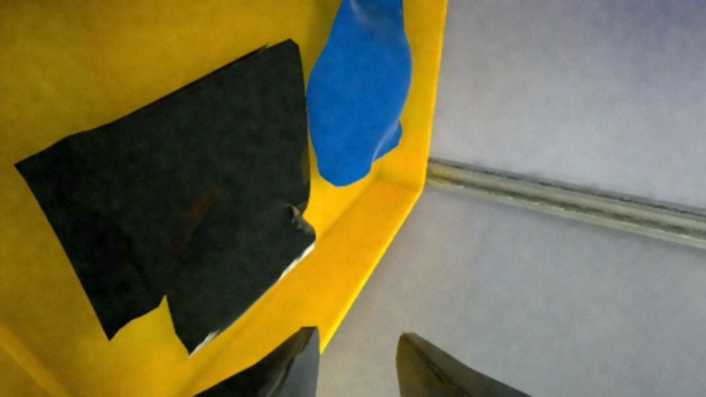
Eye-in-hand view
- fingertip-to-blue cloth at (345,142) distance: 180 mm.
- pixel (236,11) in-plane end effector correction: 63 mm left, 79 mm up.
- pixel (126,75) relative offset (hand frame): 94 mm left, 58 mm up, 76 mm forward.
